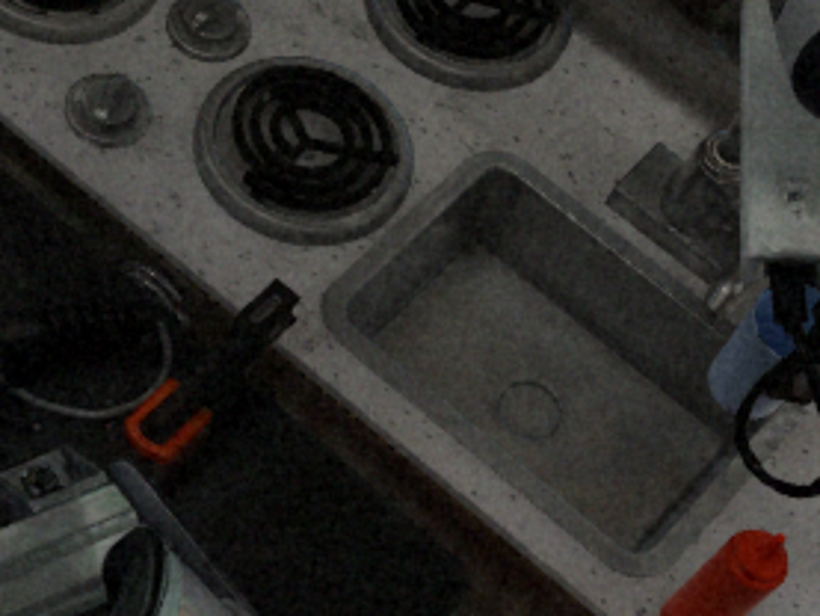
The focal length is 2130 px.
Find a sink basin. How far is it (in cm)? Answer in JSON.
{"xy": [484, 288], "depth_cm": 134.9}
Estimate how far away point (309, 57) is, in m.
1.316
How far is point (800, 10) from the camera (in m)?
0.778
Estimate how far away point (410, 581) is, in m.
1.014
